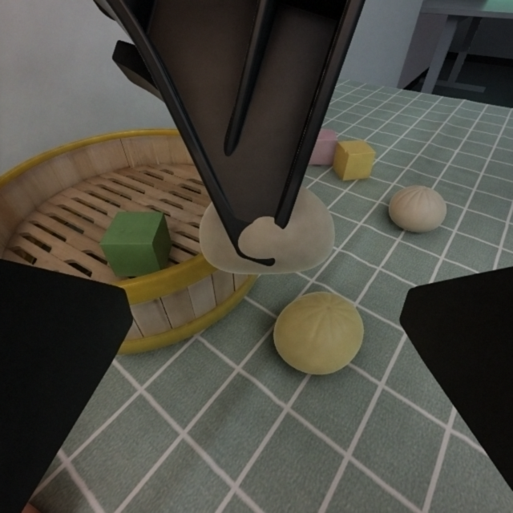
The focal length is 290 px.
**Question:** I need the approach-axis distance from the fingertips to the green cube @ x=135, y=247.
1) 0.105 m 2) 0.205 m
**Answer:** 1) 0.105 m

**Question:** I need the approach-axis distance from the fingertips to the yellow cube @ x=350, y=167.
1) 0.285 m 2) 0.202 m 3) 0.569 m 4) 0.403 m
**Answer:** 1) 0.285 m

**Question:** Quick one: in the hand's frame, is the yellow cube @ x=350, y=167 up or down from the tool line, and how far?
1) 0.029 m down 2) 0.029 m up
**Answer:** 1) 0.029 m down

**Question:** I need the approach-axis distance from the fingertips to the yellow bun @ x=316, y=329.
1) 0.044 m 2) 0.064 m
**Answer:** 2) 0.064 m

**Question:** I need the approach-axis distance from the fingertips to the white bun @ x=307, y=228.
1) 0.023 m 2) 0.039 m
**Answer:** 1) 0.023 m

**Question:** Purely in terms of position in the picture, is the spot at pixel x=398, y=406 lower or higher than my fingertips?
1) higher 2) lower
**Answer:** 2) lower

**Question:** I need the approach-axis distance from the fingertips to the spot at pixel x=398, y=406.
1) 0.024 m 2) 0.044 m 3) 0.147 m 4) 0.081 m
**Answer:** 2) 0.044 m

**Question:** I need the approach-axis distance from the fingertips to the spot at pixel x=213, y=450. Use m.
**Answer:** 0.023 m.

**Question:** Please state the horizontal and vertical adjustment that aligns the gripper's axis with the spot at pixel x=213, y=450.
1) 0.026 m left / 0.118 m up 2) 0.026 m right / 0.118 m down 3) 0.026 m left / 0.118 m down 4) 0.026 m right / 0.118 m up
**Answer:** 3) 0.026 m left / 0.118 m down

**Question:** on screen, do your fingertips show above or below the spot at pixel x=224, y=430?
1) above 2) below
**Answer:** 1) above

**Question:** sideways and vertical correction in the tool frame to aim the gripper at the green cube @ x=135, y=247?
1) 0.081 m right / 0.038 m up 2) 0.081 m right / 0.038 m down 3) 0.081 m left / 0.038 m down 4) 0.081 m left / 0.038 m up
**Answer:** 3) 0.081 m left / 0.038 m down

